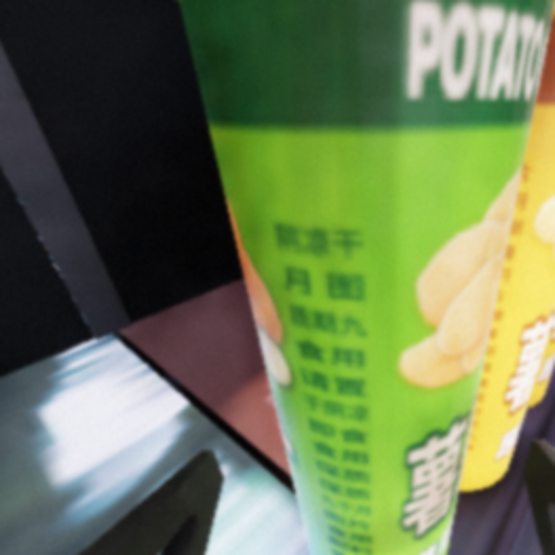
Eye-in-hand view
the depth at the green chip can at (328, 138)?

5.4 cm, roughly.

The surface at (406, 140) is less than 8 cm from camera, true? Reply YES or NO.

YES

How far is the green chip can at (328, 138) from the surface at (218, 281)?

38.9 cm

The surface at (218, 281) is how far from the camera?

Roughly 43.7 cm from the viewpoint.

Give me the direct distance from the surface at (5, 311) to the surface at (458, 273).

It's about 36.0 cm.

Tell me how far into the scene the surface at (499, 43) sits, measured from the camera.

I'd say 4.6 cm.

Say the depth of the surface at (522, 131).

5.5 cm, roughly.

